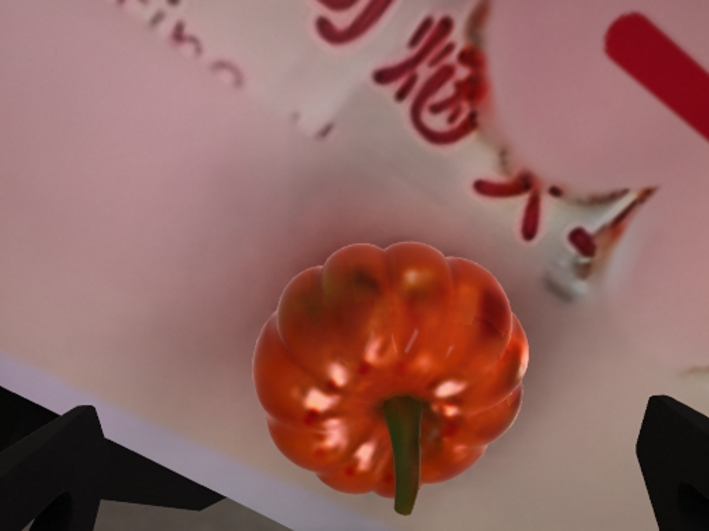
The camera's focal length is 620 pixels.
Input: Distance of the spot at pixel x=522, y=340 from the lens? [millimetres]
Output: Roughly 186 millimetres.
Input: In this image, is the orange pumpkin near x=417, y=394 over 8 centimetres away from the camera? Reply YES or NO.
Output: YES.
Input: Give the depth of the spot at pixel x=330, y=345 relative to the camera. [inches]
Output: Roughly 6.7 inches.
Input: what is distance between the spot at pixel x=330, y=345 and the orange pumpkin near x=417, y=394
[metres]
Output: Roughly 0.030 metres.
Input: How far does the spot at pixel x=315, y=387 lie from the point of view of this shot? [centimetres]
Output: Roughly 17.5 centimetres.
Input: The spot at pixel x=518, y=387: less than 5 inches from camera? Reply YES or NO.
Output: NO.
